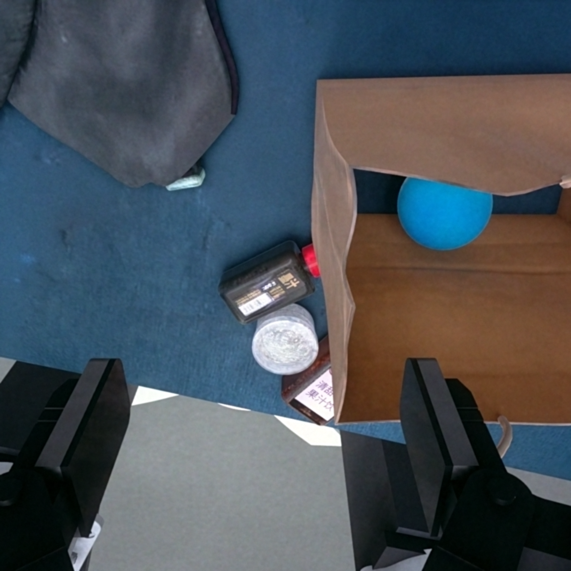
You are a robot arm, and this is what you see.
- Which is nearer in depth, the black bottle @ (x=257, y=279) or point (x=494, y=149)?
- point (x=494, y=149)
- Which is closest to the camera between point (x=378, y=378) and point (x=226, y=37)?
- point (x=378, y=378)
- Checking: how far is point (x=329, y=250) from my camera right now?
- 292 mm
